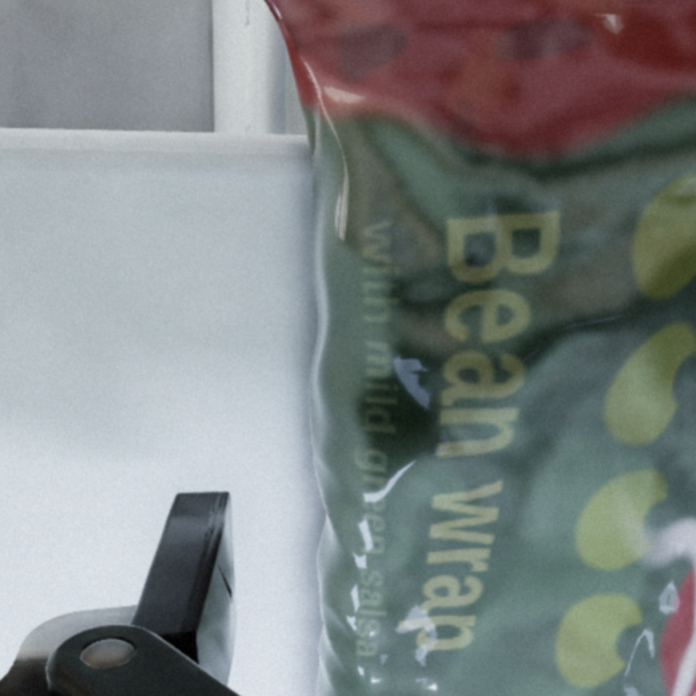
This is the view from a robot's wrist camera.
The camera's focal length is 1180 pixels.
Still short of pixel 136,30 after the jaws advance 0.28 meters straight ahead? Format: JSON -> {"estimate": false}
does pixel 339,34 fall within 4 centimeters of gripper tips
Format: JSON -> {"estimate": false}
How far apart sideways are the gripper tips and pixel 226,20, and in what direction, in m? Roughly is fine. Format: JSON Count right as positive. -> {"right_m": -0.06}
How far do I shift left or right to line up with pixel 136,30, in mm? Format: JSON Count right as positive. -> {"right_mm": -76}
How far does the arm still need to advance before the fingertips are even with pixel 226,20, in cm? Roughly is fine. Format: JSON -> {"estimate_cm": 15}
